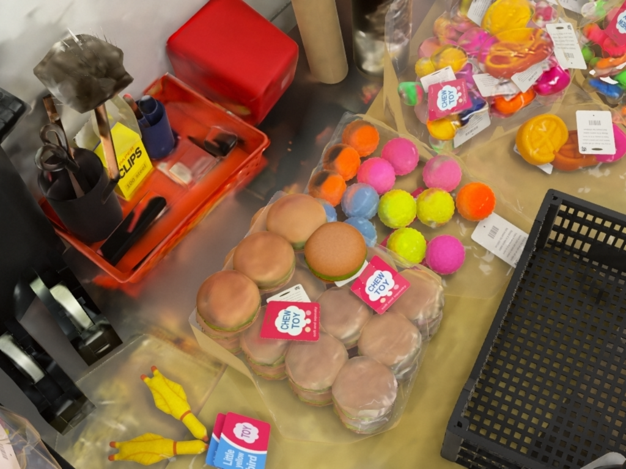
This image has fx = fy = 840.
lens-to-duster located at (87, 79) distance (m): 1.12
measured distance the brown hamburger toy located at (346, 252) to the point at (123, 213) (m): 0.43
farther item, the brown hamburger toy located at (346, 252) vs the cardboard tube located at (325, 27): cardboard tube
